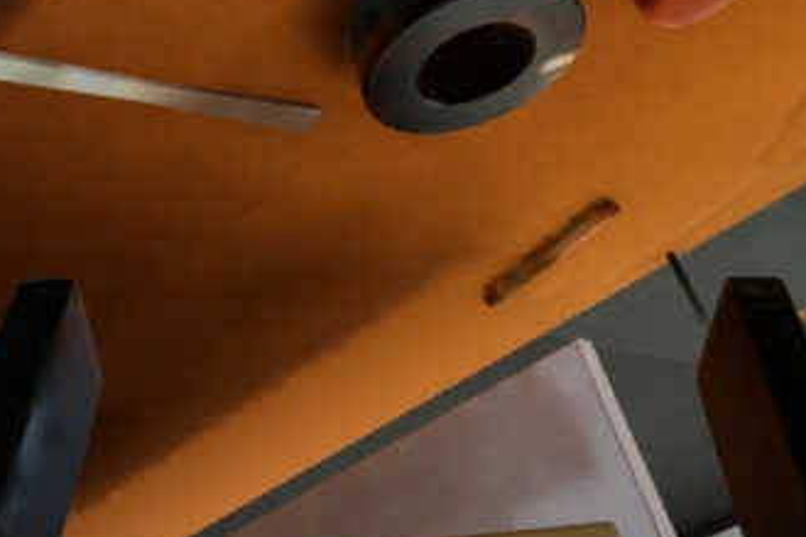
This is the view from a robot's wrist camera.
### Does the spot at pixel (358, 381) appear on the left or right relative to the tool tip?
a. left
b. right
a.

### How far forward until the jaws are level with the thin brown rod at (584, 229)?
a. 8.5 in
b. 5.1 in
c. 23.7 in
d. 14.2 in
a.

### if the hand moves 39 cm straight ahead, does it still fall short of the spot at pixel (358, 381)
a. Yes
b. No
b.

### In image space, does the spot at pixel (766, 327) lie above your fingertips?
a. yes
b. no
b.

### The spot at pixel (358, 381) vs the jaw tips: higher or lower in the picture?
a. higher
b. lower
b.

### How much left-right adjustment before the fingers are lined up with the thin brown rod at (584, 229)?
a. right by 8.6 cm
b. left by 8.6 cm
a.

